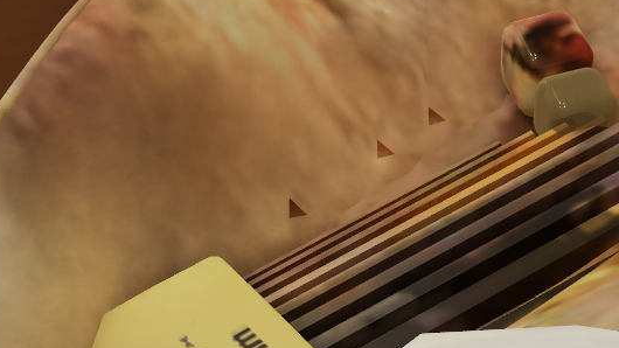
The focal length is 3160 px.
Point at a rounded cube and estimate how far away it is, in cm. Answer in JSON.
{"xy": [534, 48], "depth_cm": 56.9}
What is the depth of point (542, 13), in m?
0.59
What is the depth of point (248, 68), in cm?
56.1
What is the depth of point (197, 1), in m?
0.56
